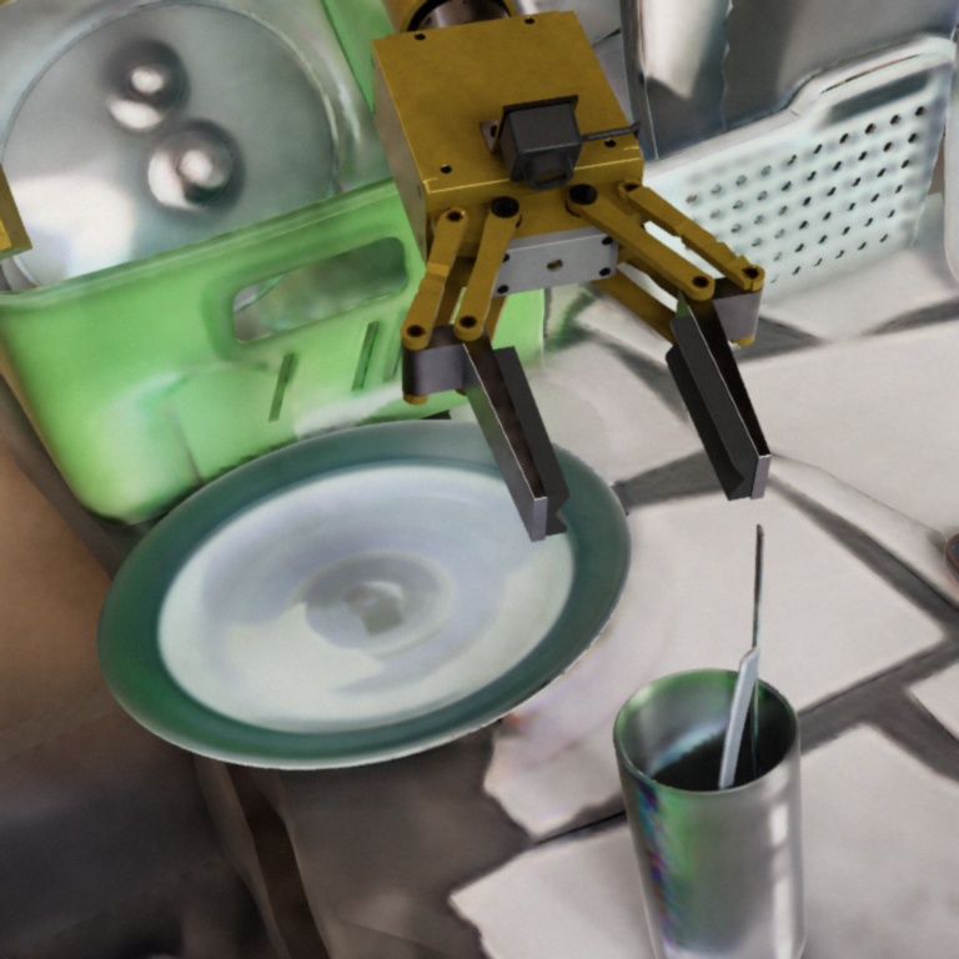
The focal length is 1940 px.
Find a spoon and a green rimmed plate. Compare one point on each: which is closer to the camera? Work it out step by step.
Spoon: pixel (757, 624), depth ≈ 66.5 cm
Green rimmed plate: pixel (365, 628), depth ≈ 91.5 cm
Compare the depths: 66.5 < 91.5
Answer: spoon
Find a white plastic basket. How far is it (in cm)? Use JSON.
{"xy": [852, 108], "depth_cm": 103.3}
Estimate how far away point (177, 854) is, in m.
1.74
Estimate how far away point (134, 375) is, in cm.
96.6
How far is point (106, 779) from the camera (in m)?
1.66
